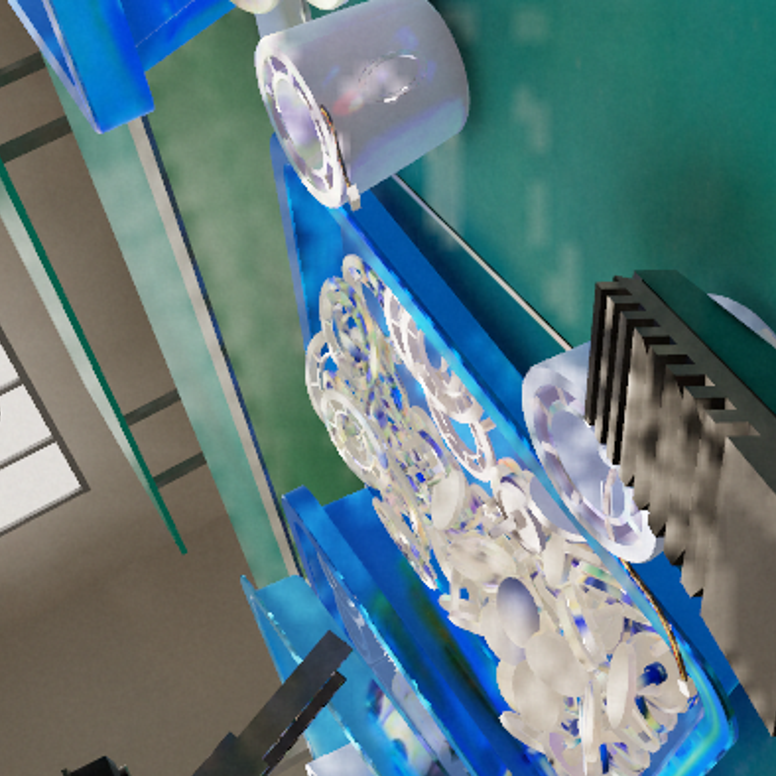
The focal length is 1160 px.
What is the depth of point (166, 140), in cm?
89.7
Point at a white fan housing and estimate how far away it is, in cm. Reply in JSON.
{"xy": [335, 103], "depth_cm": 36.3}
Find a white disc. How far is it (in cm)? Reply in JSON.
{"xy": [511, 503], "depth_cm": 47.8}
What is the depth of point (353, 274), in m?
0.571
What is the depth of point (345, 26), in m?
0.371
